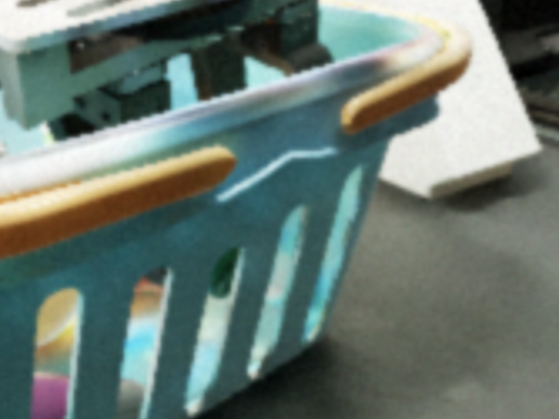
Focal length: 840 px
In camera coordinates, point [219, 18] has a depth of 0.227 m.
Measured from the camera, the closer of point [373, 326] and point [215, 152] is point [215, 152].
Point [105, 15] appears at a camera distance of 0.205 m.
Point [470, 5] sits 0.516 m from the camera.
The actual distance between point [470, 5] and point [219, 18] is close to 0.322 m.
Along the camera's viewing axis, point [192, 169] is 0.203 m out.
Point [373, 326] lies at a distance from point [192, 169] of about 0.193 m.
